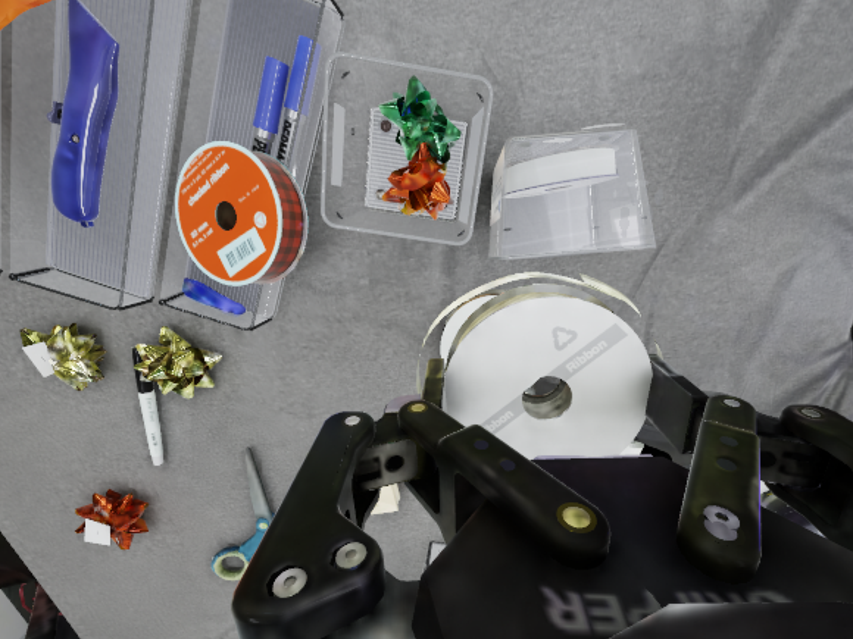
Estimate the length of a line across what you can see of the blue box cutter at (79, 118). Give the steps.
Actual span ≈ 12.8 cm
Edges: (63, 215), (96, 17)
Span in pixels = √((96 − 63)² + (215 − 17)²) = 201 px
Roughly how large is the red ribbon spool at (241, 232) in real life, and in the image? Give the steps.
Actual span ≈ 9.5 cm
Edges: (241, 145), (241, 284)
Span in pixels = 284 − 145 = 139 px
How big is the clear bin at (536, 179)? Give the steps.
Actual span ≈ 10.2 cm
Edges: (491, 199), (648, 184)
Span in pixels = √((648 − 491)² + (199 − 184)²) = 158 px
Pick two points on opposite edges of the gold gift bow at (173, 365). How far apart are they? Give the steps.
Actual span ≈ 4.9 cm
Edges: (161, 390), (186, 342)
Span in pixels = √((186 − 161)² + (390 − 342)²) = 54 px
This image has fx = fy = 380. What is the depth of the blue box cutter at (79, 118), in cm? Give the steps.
Depth = focal length × actual span / span in pixels = 380 × 12.8 / 201 = 24.2 cm
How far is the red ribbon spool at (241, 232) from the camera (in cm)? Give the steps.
Depth = focal length × actual span / span in pixels = 380 × 9.5 / 139 = 26.0 cm
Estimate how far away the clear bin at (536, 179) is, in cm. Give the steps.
Depth = focal length × actual span / span in pixels = 380 × 10.2 / 158 = 24.5 cm
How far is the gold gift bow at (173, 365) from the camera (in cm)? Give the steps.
Depth = focal length × actual span / span in pixels = 380 × 4.9 / 54 = 34.5 cm
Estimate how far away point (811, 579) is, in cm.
6.3
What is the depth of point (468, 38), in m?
0.28
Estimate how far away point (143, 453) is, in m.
0.39
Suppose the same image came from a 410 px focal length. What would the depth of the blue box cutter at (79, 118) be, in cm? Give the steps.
Depth = focal length × actual span / span in pixels = 410 × 12.8 / 201 = 26.1 cm
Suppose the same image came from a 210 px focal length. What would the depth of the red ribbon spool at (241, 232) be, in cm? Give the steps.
Depth = focal length × actual span / span in pixels = 210 × 9.5 / 139 = 14.4 cm
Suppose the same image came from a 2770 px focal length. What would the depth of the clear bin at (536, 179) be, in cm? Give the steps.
Depth = focal length × actual span / span in pixels = 2770 × 10.2 / 158 = 178.8 cm
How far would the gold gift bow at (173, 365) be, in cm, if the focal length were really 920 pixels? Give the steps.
Depth = focal length × actual span / span in pixels = 920 × 4.9 / 54 = 83.5 cm
